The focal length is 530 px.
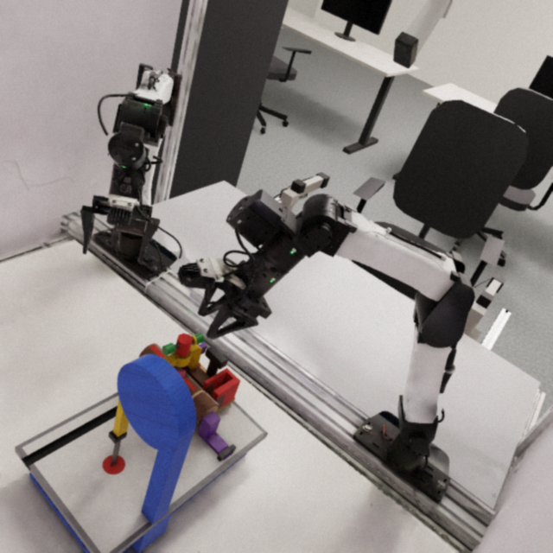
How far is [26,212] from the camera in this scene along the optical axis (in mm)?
1242

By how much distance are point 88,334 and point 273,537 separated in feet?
1.791

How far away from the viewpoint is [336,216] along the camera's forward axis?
0.746 meters

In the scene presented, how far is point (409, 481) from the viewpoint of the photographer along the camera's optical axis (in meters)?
1.031

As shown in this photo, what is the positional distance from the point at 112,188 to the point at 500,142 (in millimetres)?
1877

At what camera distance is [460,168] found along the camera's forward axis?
235.9 cm

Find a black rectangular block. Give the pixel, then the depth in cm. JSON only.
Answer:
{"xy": [214, 364], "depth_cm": 93.8}

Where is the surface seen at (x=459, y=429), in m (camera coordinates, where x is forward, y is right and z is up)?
(1.186, 0.410, -0.343)

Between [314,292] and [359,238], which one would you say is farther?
[314,292]

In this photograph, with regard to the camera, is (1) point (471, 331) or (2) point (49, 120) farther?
(1) point (471, 331)

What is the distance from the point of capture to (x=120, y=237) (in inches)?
50.50

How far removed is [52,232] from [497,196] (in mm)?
1851

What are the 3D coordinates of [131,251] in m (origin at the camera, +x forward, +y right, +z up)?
(1.292, -0.354, 0.060)

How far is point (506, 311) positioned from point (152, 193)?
1.554 meters

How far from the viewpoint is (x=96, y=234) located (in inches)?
52.74

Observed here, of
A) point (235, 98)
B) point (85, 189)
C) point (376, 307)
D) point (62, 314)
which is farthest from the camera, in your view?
point (235, 98)

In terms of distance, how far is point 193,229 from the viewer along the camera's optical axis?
1503 mm

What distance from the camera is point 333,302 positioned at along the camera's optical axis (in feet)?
4.665

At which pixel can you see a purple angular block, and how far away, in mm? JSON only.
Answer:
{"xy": [205, 429], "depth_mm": 883}
